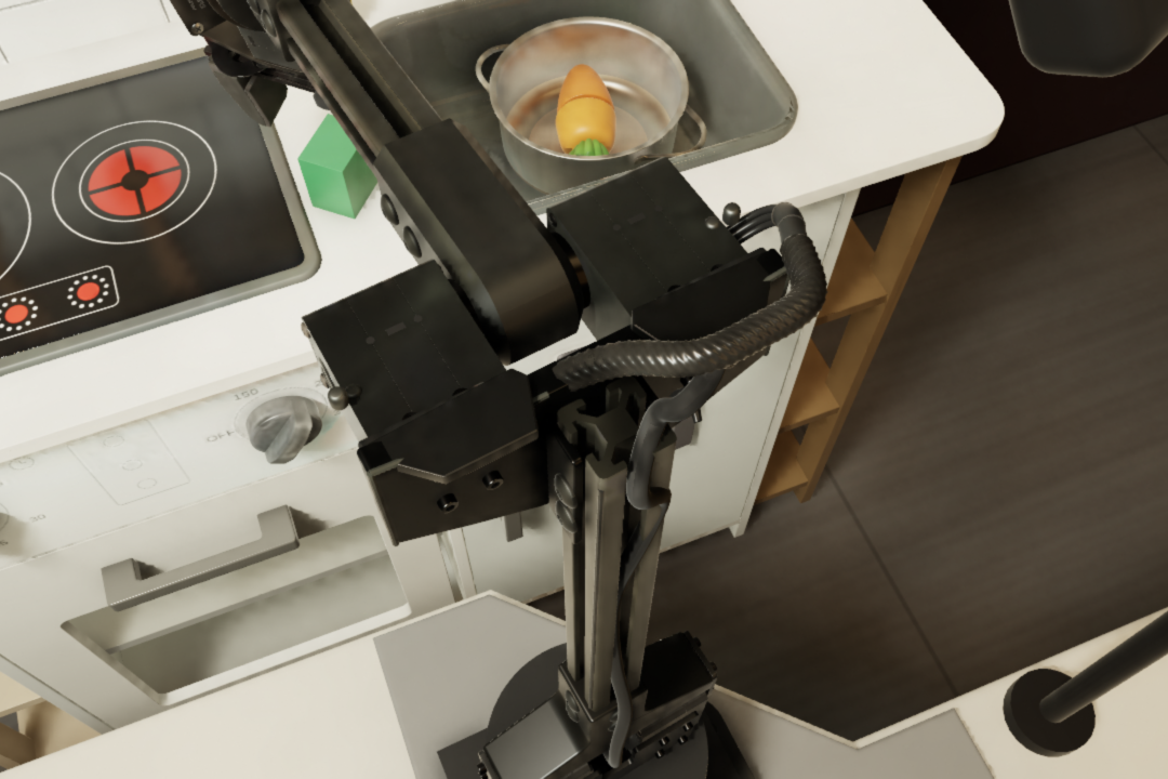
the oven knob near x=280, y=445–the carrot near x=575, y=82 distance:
11 in
